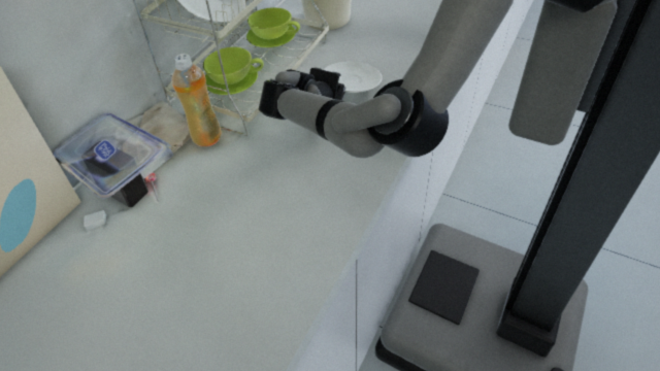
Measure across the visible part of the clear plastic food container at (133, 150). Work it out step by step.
Physical size ≈ 15.2 cm
Edges: (77, 179), (144, 129)
Size in pixels = √((144 - 77)² + (179 - 129)²) = 84 px
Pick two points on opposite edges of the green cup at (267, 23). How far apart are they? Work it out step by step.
Physical size ≈ 10.9 cm
Edges: (250, 28), (290, 18)
Size in pixels = √((290 - 250)² + (28 - 18)²) = 41 px
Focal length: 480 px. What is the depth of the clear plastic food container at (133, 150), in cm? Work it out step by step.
Distance = focal length · physical size / size in pixels = 480 · 15.2 / 84 = 86.9 cm
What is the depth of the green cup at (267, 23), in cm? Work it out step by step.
Distance = focal length · physical size / size in pixels = 480 · 10.9 / 41 = 127.6 cm
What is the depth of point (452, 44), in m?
0.574
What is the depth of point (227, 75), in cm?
104.5
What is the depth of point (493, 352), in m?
1.289
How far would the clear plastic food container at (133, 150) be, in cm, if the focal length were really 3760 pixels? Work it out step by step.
Distance = focal length · physical size / size in pixels = 3760 · 15.2 / 84 = 680.4 cm
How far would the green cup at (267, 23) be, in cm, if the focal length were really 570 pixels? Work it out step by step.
Distance = focal length · physical size / size in pixels = 570 · 10.9 / 41 = 151.5 cm
